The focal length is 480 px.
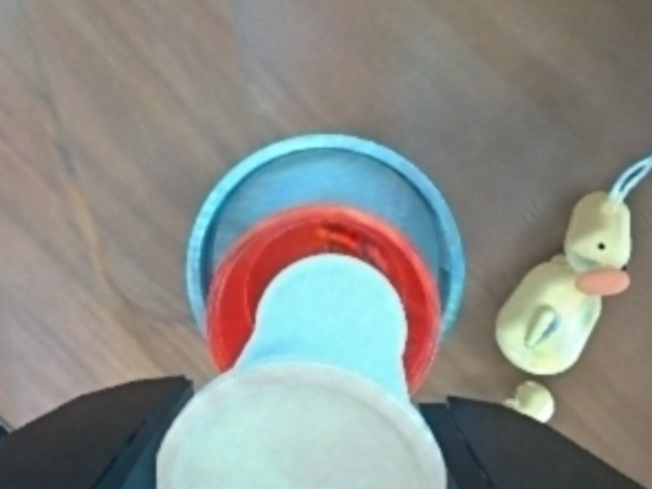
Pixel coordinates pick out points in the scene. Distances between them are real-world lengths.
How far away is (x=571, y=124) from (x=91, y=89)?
18.7 centimetres

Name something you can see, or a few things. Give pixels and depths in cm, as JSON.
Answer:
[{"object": "white cylinder", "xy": [311, 450], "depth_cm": 5.0}, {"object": "small cream toy", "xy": [551, 305], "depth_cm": 17.0}]

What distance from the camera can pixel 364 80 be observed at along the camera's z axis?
0.181 meters

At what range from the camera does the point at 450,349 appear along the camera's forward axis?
201 mm

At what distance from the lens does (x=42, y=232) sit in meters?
0.195

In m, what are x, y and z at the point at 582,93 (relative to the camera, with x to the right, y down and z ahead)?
(0.100, -0.059, 0.180)

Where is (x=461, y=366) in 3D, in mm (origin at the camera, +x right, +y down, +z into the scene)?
(56, 48, 202)

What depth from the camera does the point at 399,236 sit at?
9.5 cm

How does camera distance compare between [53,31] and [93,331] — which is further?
[93,331]

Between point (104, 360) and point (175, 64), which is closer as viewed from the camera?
point (175, 64)

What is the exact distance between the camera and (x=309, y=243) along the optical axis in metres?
0.121

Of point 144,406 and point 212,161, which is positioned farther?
point 212,161

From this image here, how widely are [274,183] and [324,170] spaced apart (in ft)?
0.043

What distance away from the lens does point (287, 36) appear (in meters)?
0.178

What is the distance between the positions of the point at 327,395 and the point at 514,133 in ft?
0.540

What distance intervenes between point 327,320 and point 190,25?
156 mm

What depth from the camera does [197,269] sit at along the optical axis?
0.115m

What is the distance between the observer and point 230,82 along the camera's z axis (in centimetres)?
18.2
